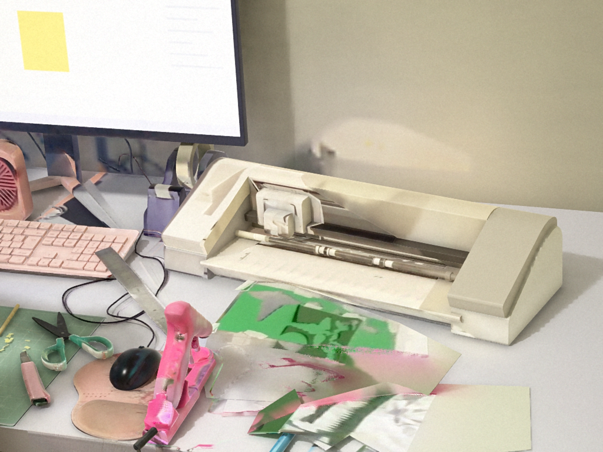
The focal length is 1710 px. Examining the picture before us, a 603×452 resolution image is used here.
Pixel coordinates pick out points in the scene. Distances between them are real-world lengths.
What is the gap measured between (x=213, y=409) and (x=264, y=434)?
9.6 centimetres

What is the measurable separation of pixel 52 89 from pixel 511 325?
88.8 centimetres

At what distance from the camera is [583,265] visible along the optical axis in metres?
2.560

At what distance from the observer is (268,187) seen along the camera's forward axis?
2.620 metres

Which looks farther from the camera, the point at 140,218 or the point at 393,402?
the point at 140,218

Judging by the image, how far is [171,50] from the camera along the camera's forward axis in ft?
8.807

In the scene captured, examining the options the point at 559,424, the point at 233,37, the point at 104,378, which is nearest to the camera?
the point at 559,424

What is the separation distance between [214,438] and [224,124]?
0.681 metres

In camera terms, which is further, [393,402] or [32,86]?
[32,86]

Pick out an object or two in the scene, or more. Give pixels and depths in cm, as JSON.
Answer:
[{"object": "black computer mouse cable", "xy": [107, 322], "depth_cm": 247.1}, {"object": "green paper sheet", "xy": [297, 348], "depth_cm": 234.6}, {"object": "white cutting machine", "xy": [344, 258], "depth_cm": 254.9}, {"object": "pink keyboard", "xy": [28, 243], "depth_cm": 267.9}, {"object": "pink hot glue gun", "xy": [177, 357], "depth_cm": 219.9}, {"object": "steel ruler", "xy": [114, 265], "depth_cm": 260.2}]

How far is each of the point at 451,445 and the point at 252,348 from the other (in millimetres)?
356

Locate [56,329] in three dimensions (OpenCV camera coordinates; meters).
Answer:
(-0.351, 0.149, 2.450)

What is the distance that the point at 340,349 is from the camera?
233.5cm

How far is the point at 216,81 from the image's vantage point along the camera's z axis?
105.65 inches

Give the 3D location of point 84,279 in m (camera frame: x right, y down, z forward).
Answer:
(-0.330, 0.082, 2.609)

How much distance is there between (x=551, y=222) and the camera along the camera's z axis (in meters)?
2.433

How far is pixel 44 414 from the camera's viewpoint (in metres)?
2.260

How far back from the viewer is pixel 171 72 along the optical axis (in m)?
2.701
